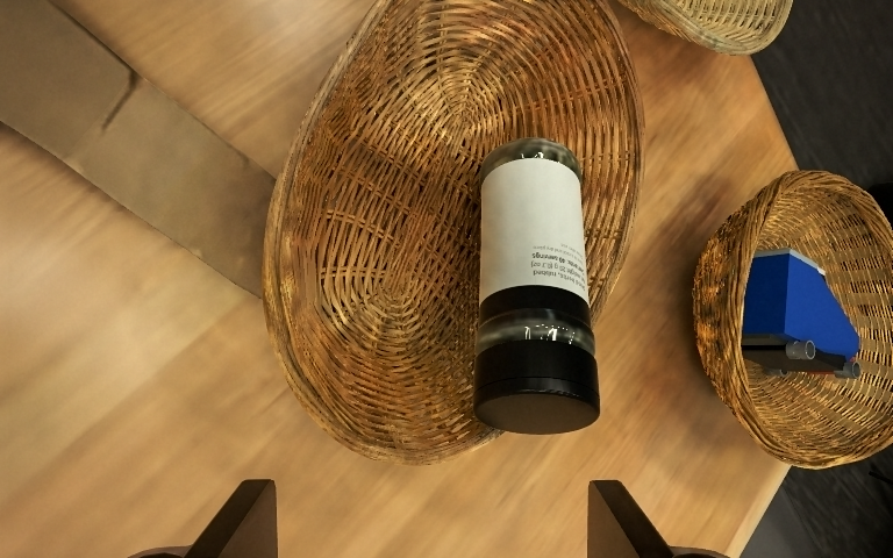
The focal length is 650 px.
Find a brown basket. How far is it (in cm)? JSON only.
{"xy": [726, 372], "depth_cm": 35.2}
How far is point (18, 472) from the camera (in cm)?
22.7
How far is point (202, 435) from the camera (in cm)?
26.0
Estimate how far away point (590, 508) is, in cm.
14.3
